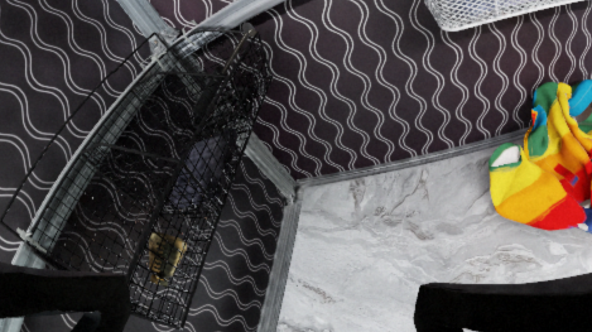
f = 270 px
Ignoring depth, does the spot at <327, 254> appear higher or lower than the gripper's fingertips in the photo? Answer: Higher.
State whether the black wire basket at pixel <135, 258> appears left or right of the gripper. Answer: Left.
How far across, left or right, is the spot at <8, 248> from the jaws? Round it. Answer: 11 in to the left.
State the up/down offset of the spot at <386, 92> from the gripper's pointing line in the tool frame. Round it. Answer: 6 in up.
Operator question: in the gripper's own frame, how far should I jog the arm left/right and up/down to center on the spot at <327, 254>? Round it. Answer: 3 in to the right, then 6 in down.
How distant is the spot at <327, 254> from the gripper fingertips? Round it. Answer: 17 in.
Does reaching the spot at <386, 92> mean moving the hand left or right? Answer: Right.
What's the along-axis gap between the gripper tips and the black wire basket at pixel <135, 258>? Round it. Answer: 3 in.
